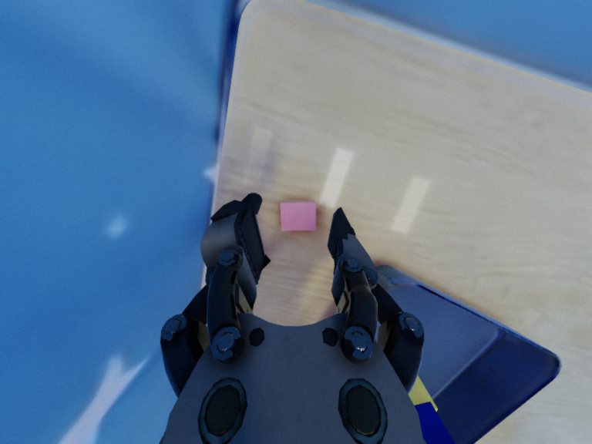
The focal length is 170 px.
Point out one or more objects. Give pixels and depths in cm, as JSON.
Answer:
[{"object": "pink block", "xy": [297, 220], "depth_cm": 14.5}]

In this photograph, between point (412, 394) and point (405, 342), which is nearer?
point (405, 342)

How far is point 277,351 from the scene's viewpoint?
0.06m

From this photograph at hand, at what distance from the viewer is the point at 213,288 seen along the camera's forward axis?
2.58 inches

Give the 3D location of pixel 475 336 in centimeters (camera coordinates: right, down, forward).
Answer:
(19.7, 12.6, 18.8)

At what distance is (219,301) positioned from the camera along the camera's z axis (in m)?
0.06

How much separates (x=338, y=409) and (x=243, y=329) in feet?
0.12

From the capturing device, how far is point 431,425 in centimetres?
15.6

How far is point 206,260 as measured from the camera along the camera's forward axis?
87 millimetres

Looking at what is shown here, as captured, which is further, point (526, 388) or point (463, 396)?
point (463, 396)

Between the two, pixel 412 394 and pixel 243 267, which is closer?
pixel 243 267

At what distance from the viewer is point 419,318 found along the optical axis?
0.18 meters

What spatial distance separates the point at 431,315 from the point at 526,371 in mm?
93

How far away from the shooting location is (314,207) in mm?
142

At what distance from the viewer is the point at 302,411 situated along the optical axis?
0.156ft

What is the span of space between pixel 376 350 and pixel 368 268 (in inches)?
1.48

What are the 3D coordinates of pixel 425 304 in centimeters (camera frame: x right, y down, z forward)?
(13.5, 8.7, 17.9)

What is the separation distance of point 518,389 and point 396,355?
0.24m
